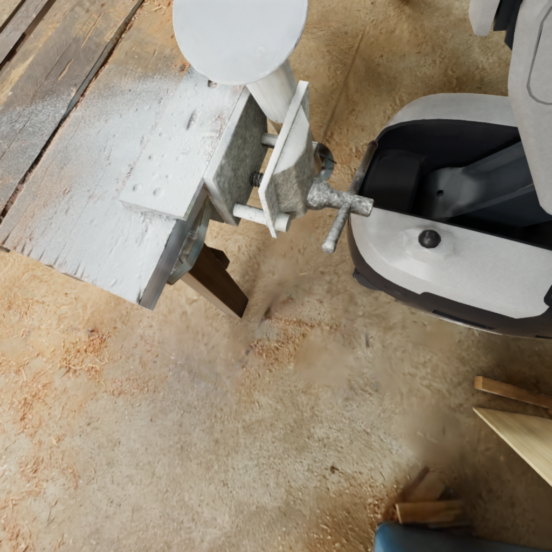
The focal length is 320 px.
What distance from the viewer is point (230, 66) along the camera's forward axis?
0.983 ft

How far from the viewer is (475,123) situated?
83.2 centimetres

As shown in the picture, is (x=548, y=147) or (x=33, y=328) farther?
(x=33, y=328)

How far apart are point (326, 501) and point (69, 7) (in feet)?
4.212

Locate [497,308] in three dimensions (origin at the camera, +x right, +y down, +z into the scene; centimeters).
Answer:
(50.2, 7.3, 73.0)

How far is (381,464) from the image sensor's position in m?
0.940

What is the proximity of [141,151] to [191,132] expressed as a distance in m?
0.076

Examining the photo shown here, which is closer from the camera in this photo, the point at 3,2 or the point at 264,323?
the point at 3,2

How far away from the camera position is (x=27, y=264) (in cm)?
130.0

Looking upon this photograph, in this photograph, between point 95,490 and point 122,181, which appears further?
point 95,490

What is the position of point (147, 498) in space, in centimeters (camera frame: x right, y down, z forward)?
(-39.2, 67.9, 98.3)

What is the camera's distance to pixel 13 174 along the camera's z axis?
1.499 feet

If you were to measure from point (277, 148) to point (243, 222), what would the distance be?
0.829 meters

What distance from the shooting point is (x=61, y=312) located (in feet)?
3.952

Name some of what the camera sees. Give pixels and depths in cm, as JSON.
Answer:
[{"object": "wooden board", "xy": [517, 433], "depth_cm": 78.4}, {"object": "bench vise", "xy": [296, 171], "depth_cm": 42.8}]

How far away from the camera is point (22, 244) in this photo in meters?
0.417

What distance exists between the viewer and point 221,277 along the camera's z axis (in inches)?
32.00

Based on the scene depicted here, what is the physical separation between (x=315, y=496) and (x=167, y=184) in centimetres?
95.5
